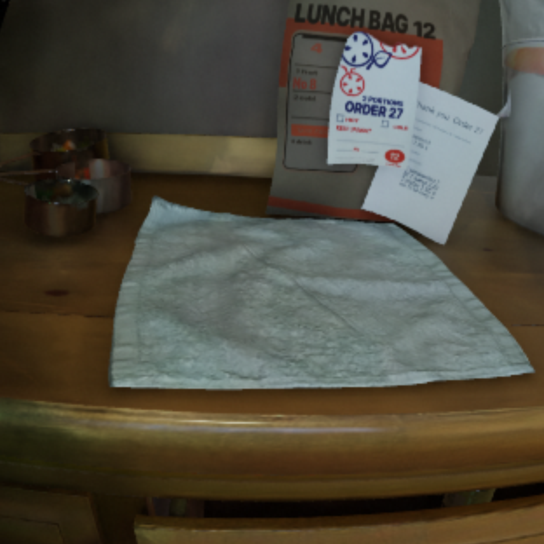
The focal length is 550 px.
**Question:** At what distance from the camera does the surface at 316,380 appear, in meters? Just the number.
**Answer:** 0.254

**Question:** Which one is more distant from the lens: the metal cups at 102,182 or the cloth at 347,288?
**Answer:** metal cups

**Question:** Does the camera see the surface at 215,34 from a shorter distance than the surface at 128,253? (Y/N)
**Answer:** N

**Question:** What distance separates the paper bag at 424,143 from the camera, in meters? Just the number.
**Answer:** 0.435

**Question:** In this photo, does the surface at 279,457 lie less than 0.5 m from the point the shot was taken from? (Y/N)
**Answer:** Y

